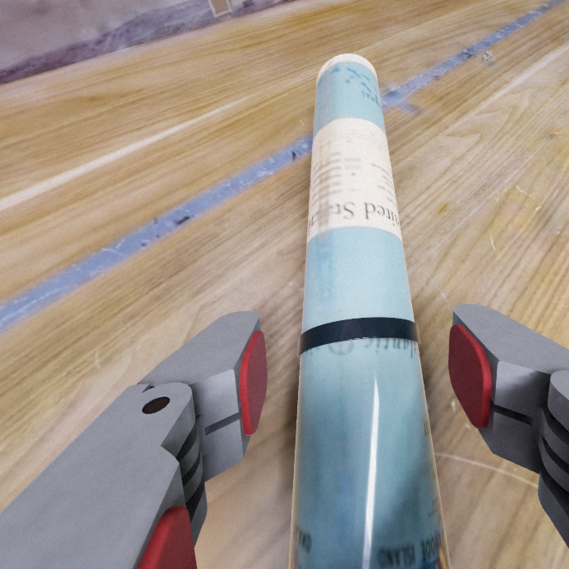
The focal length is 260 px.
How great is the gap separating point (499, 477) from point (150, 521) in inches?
6.95

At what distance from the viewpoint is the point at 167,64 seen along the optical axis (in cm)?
29.7

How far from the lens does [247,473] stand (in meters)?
0.163

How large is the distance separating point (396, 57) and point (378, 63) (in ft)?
0.104

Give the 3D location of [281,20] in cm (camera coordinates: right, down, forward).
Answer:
(-0.2, -38.8, 31.7)

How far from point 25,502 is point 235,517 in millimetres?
123

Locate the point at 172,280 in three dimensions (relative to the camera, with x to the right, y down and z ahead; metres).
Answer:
(-0.072, -0.009, 0.205)

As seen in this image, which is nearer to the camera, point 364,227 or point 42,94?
point 364,227

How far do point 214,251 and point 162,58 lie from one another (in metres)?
0.282

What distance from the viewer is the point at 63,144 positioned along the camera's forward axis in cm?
26.4

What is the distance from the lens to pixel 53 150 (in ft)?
0.860

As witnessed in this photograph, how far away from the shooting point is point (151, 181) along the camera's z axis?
9.37 inches

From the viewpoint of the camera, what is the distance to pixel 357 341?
11.6 cm

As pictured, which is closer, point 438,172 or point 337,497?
point 337,497

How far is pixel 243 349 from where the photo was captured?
0.102 m

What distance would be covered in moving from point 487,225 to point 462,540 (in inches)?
7.82

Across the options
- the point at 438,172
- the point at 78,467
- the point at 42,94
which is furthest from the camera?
the point at 42,94

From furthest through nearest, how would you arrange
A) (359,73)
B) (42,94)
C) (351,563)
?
(42,94) > (359,73) > (351,563)

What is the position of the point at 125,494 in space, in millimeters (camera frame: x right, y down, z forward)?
(-25, 35, 60)

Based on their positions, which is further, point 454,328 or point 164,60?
point 164,60

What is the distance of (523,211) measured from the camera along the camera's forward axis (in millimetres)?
181

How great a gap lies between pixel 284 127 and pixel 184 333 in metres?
0.207

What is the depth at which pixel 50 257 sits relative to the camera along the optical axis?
22.3cm
